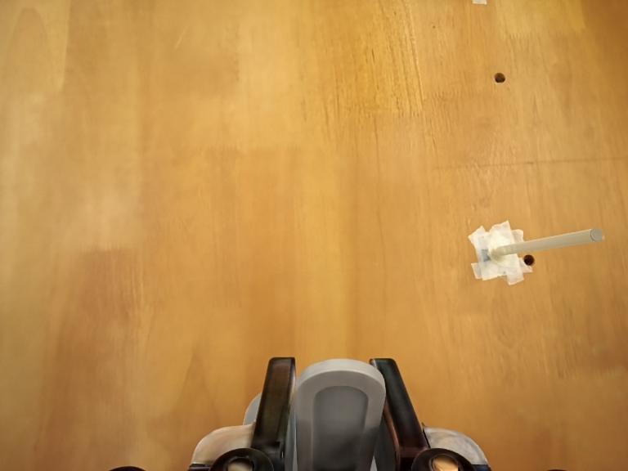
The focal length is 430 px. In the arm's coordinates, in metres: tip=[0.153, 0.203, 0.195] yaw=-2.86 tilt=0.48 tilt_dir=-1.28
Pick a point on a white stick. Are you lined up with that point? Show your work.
White stick: at (578, 239)
Going straight down, the gripper lands at: (321, 351)
Error right in the picture ≈ 0.148 m
Error up in the picture ≈ 0.068 m
Picture right, in the arm's axes = (cos(yaw), sin(yaw)) = (cos(-2.86), sin(-2.86)) = (-0.961, -0.278)
Picture up, in the arm's axes = (-sin(yaw), cos(yaw)) = (0.278, -0.961)
Move = error right × picture right + error up × picture up = 0.148 × (-0.961, -0.278) + 0.068 × (0.278, -0.961) = (-0.123, -0.106) m
New position = tip + move = (0.153, 0.203) + (-0.123, -0.106) = (0.030, 0.097) m
Length of the move = √((-0.123)² + (-0.106)²) = 0.162 m
Lined up (within 0.02 m)? 0.162 ≥ 0.02, so no
